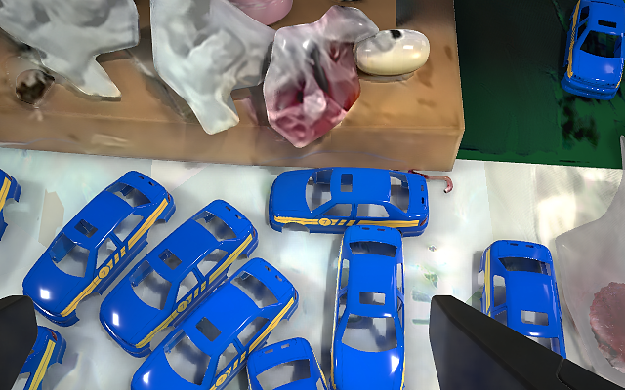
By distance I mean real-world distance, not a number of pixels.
| est. distance the spot at <357, 188> to the spot at <274, 312> | 0.114 metres |
| farther from lens, the spot at <181, 334> or the spot at <427, 158> | the spot at <427, 158> |
| shallower of the spot at <230, 331> and the spot at <357, 188> | the spot at <230, 331> |
| estimated 3D distance, the spot at <230, 331> to the spot at <12, 193> | 0.241 metres |
